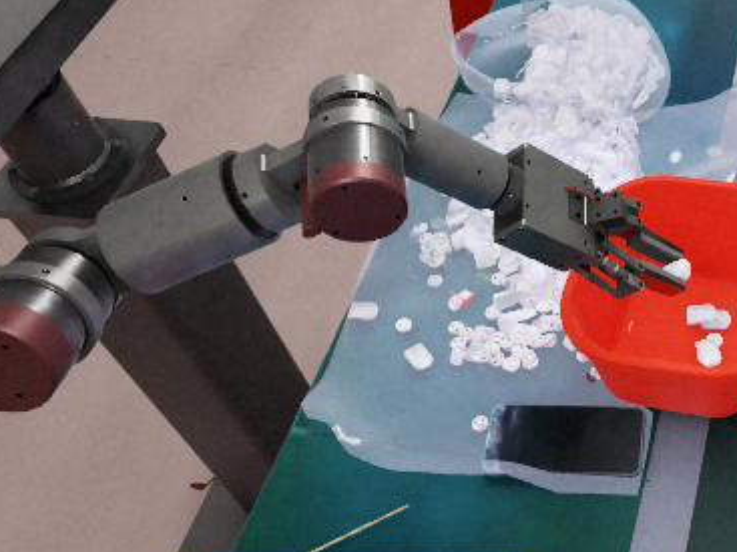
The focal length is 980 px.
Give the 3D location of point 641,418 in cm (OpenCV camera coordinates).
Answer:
(27.8, 14.7, 97.8)

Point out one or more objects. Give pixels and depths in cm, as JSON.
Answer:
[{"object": "clear bag", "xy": [629, 45], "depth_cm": 124.0}, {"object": "clear plastic sheet", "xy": [394, 396], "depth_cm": 109.5}]

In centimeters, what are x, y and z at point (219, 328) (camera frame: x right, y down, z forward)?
(-19.7, 7.8, 149.8)

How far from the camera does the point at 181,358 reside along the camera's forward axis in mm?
1473

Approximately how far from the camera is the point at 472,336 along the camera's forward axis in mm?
1119

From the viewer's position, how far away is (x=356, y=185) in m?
0.682

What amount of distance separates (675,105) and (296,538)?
0.745m

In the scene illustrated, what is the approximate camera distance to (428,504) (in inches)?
39.60

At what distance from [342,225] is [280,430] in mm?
1002

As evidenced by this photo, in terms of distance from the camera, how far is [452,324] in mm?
1145

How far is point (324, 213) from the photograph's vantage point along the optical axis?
70.3 centimetres

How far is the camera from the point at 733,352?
1.011 metres

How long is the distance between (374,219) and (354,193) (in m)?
0.029

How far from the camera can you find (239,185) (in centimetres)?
74.3
